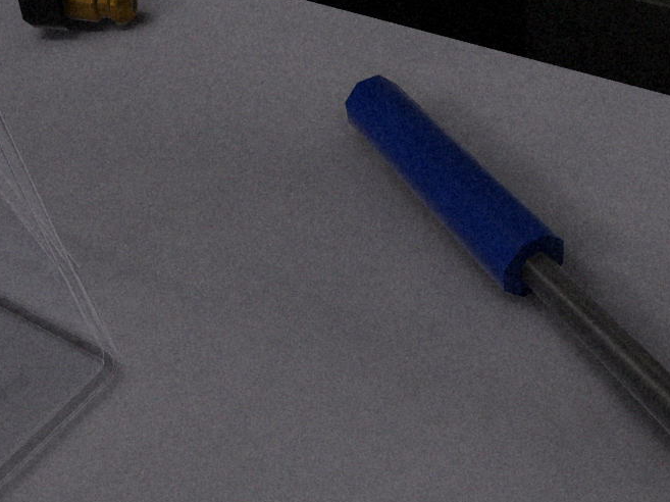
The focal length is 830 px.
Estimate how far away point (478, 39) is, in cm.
71.4
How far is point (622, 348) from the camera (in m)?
0.137
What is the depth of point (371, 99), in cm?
19.4
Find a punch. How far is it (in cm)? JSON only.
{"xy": [538, 255], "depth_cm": 15.5}
